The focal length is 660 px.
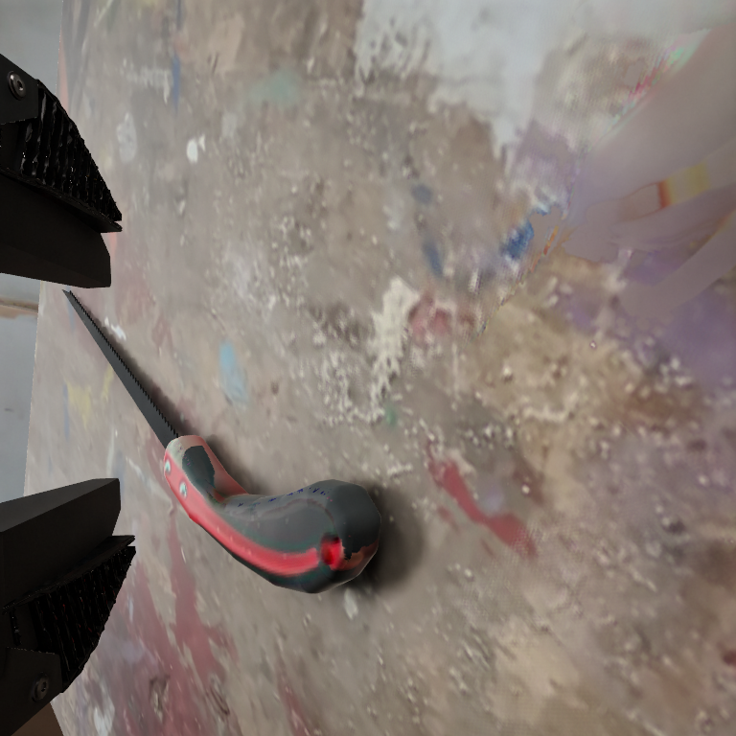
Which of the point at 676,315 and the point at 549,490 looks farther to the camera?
the point at 549,490

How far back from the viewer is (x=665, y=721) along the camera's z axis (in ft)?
0.54

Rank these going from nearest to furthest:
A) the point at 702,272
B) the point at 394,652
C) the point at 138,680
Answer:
the point at 702,272
the point at 394,652
the point at 138,680

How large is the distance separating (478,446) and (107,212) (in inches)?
4.98

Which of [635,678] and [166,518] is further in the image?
[166,518]

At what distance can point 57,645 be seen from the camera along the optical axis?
138 millimetres

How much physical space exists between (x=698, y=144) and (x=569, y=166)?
3.4cm

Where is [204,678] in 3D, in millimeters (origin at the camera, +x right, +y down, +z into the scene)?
(-87, 165, 349)

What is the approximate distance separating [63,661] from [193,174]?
25.9cm

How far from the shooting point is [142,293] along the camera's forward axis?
39.2cm

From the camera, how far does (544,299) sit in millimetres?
186

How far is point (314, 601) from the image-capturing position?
0.27 m

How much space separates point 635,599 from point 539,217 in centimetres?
10.6

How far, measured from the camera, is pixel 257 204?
0.29 metres

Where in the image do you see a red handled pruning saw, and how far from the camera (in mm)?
[319, 540], 236 mm

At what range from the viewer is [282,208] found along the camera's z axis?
281mm

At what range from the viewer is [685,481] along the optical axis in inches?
6.23

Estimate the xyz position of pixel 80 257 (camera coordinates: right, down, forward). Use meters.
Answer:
(-0.073, -0.028, 0.165)
